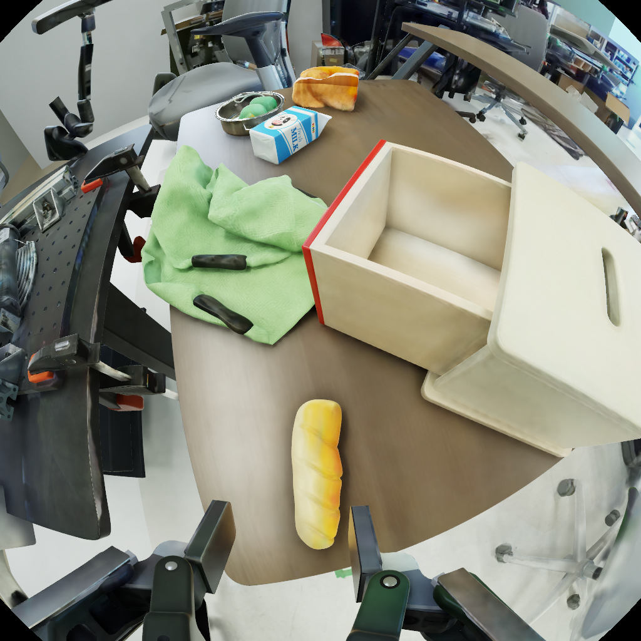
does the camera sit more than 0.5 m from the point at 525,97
No.
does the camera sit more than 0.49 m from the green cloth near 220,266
No.
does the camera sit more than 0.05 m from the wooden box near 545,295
Yes.
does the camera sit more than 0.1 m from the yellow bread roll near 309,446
Yes.
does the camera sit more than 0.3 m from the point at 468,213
No.
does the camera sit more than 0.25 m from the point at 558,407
No.
